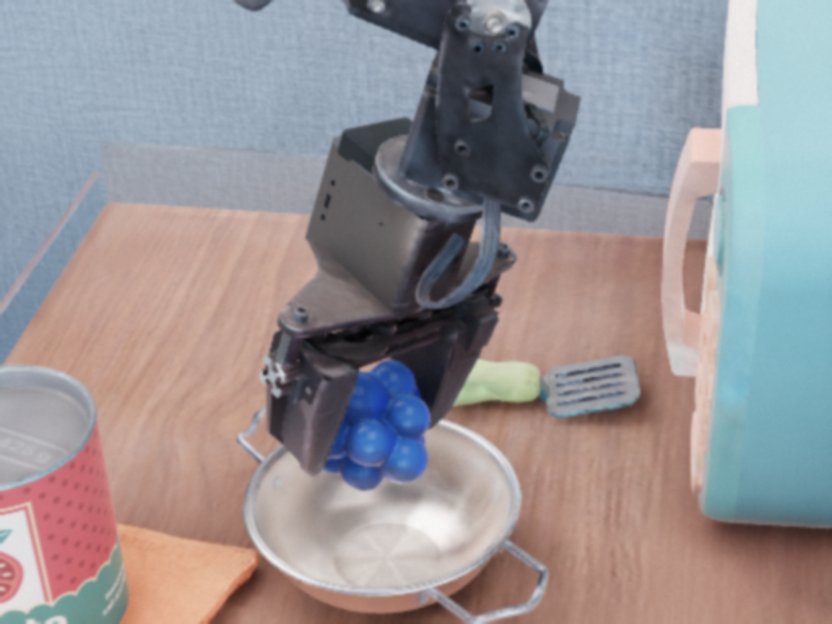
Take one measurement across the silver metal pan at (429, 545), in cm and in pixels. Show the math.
Actual span ≈ 9.6 cm
Edge pixels: (243, 506), (514, 525)
Span in the image = √((514 - 243)² + (525 - 506)²) = 272 px
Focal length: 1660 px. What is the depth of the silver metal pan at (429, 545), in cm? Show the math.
Depth = focal length · actual span / span in the image = 1660 · 9.6 / 272 = 58.6 cm
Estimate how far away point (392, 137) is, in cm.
52.8
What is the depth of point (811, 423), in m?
0.556
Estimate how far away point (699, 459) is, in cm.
60.2
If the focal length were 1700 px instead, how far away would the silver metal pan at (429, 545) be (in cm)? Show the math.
Depth = focal length · actual span / span in the image = 1700 · 9.6 / 272 = 60.0 cm
